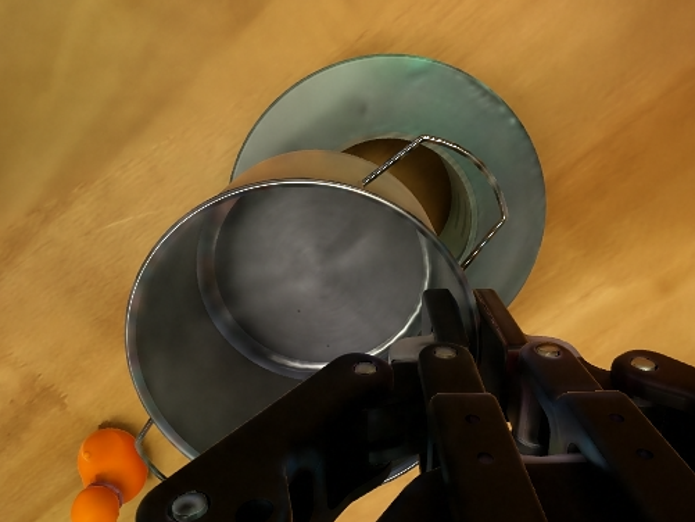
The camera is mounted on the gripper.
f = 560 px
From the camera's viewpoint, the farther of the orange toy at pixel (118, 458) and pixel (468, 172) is the orange toy at pixel (118, 458).
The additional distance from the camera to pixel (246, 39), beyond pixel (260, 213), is 5.9 cm.
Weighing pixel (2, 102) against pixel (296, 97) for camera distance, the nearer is pixel (296, 97).
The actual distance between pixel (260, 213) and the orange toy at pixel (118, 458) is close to 19.8 cm.
